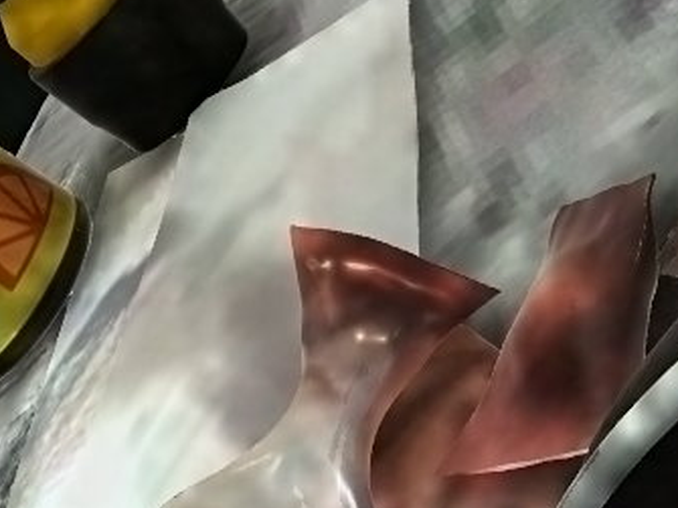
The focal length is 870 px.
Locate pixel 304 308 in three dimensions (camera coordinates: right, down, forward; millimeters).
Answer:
(-5, 9, 147)

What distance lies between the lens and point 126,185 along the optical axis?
33.6 cm

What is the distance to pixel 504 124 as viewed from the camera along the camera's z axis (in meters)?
0.200

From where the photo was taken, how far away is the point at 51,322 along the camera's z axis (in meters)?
0.308

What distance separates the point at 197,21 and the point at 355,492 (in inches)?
8.46

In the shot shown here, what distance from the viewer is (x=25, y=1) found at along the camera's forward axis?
0.297 meters

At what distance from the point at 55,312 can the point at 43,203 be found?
3.7 cm

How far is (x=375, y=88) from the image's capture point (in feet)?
0.805

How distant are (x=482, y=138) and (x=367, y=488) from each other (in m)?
0.098

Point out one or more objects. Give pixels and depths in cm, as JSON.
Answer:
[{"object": "twisted wrapper", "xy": [377, 298], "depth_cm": 14.6}]

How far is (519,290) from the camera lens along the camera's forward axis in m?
0.166

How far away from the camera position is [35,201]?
12.28 inches

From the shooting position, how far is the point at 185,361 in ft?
0.749

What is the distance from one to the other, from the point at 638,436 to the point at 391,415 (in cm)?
9.3

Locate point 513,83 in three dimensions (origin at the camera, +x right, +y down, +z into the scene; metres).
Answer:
(0.041, -0.039, 0.207)
